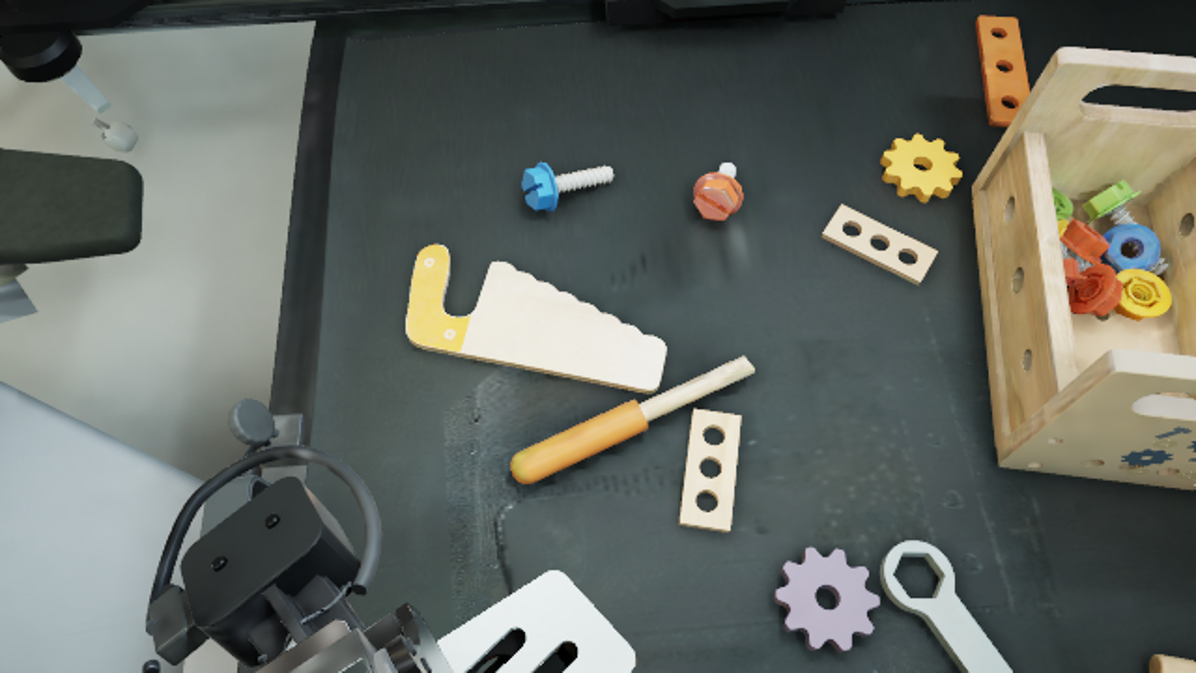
<question>How wide does the red plastic screw at x=726, y=191 measure, in centimeters?</question>
<answer>3.1</answer>
